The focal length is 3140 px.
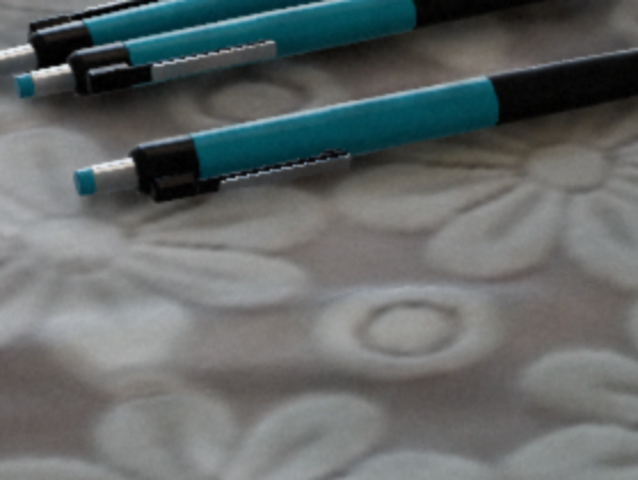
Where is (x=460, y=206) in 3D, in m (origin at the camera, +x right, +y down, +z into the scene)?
(0.027, -0.006, 0.606)

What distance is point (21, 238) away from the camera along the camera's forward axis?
59.8cm

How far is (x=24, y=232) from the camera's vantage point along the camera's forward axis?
0.600 metres

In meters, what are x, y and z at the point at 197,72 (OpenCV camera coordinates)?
(-0.025, -0.035, 0.649)

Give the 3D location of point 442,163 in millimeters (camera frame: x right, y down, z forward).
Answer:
(24, -15, 620)

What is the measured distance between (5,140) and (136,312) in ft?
0.245

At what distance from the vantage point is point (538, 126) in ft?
2.074

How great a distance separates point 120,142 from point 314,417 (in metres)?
0.108

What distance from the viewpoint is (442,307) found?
0.571 meters

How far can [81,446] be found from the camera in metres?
0.538

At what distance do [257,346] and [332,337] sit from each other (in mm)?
14

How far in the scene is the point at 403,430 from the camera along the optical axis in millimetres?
540

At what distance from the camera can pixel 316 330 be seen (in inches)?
22.30

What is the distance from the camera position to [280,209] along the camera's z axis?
0.605 meters

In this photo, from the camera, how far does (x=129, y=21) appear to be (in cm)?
65.8
